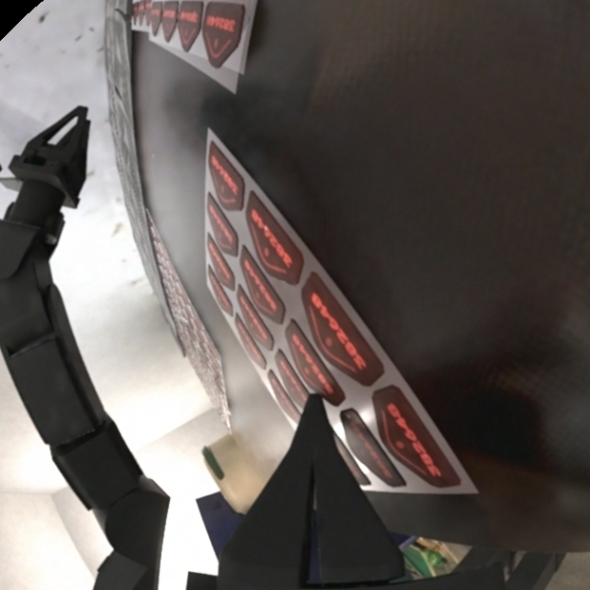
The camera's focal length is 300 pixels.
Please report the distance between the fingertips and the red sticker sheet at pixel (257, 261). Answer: About 6.2cm from the red sticker sheet at pixel (257, 261).
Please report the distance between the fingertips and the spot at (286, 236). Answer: About 7.0cm from the spot at (286, 236).
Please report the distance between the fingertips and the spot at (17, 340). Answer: About 28.9cm from the spot at (17, 340).
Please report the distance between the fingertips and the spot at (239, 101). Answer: About 12.1cm from the spot at (239, 101).
